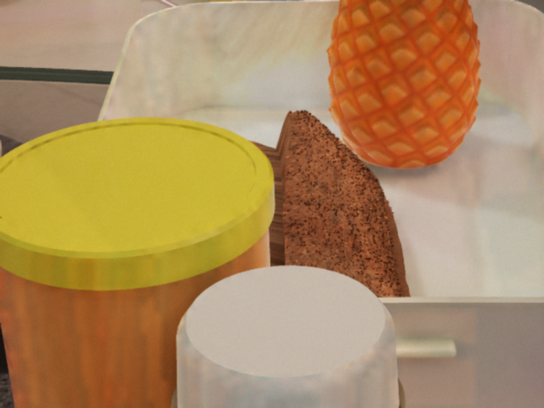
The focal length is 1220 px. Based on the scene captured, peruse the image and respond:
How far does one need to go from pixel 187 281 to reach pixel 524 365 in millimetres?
249

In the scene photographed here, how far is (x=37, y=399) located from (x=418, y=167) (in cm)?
45.0

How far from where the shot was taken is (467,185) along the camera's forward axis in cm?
70.1

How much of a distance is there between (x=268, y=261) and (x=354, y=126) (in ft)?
1.350

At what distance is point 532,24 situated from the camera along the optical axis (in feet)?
2.455

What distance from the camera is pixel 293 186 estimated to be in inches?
23.66

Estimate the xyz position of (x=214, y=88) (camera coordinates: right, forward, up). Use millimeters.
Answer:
(-37, 796, 75)

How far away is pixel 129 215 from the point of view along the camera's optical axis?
10.79 inches

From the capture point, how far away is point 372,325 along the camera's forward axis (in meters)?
0.235

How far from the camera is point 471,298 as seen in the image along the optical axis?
46.6 centimetres

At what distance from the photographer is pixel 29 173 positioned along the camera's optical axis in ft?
0.965

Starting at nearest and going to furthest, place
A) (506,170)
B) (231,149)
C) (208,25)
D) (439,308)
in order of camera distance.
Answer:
(231,149) → (439,308) → (506,170) → (208,25)

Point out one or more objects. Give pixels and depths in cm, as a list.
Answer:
- pineapple [404,59]: 66.8 cm

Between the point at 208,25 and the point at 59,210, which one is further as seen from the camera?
the point at 208,25

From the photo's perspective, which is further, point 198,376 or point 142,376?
point 142,376

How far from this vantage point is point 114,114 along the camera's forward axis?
650mm

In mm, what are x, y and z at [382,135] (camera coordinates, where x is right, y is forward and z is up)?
(63, 692, 39)

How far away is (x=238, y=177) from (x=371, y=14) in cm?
40.0
